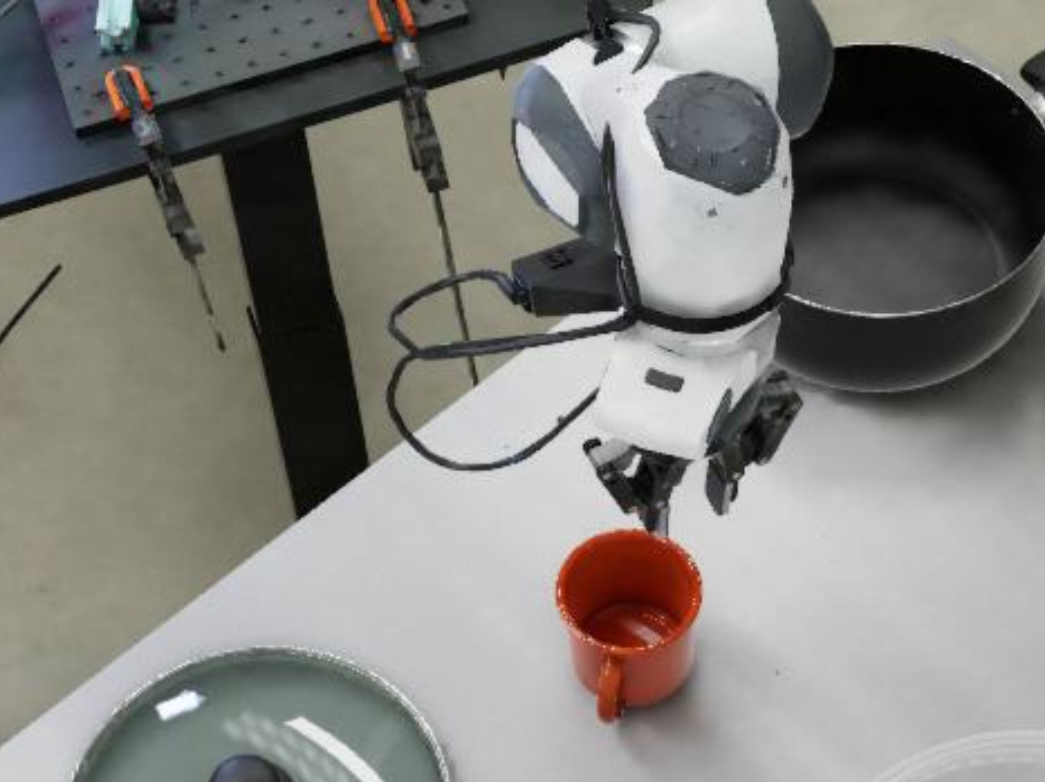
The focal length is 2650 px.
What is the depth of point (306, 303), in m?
2.264
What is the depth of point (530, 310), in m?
1.520
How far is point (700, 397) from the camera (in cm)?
142.5
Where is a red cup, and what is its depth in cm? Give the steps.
Position in the image: (637, 617)
Edge pixels: (594, 535), (672, 692)
Size in the image = sqrt((672 - 594)^2 + (692 - 535)^2) = 175 px
Real size: about 11.2 cm
Distance = focal length * real size / size in the image = 2650 * 11.2 / 175 = 169.6 cm
